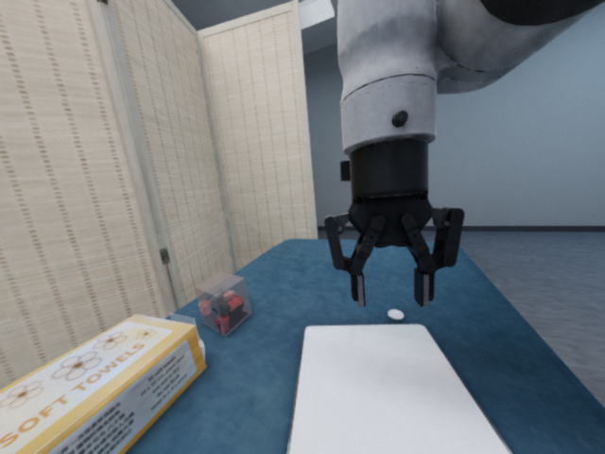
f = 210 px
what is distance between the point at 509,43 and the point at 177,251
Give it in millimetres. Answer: roughly 883mm
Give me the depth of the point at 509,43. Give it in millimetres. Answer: roughly 151mm
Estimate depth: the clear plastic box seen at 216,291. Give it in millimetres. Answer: roughly 403mm
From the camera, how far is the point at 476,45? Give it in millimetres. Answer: roughly 162mm
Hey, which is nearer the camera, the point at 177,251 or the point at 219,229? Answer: the point at 177,251
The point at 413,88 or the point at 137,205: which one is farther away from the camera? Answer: the point at 137,205
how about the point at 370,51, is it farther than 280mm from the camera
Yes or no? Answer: no
